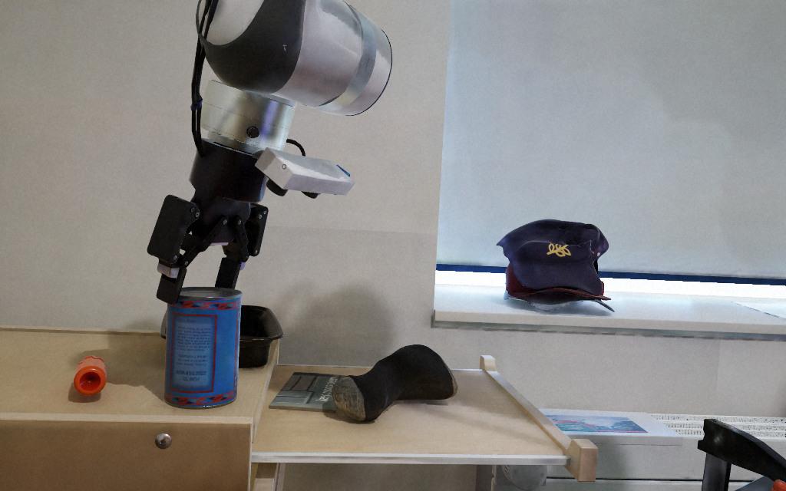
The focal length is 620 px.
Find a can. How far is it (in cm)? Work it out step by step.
Position in the image: (211, 341)
Opposite edges: (199, 409), (205, 286)
Size in the image = √((205 − 199)² + (409 − 286)²) = 123 px
Physical size ≈ 13.3 cm
Distance from the camera = focal length × physical size / size in the image = 620 × 13.3 / 123 = 67.0 cm
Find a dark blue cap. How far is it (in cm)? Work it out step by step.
Position in the image: (541, 259)
Opposite edges: (502, 249), (597, 260)
Size in the image = √((597 − 502)² + (260 − 249)²) = 96 px
Physical size ≈ 17.8 cm
Distance from the camera = focal length × physical size / size in the image = 620 × 17.8 / 96 = 115.0 cm
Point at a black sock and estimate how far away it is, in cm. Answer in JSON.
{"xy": [427, 379], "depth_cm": 76.4}
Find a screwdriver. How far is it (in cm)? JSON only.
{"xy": [91, 374], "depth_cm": 61.6}
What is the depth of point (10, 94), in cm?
99.9
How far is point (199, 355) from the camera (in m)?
0.612
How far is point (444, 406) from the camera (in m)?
0.788
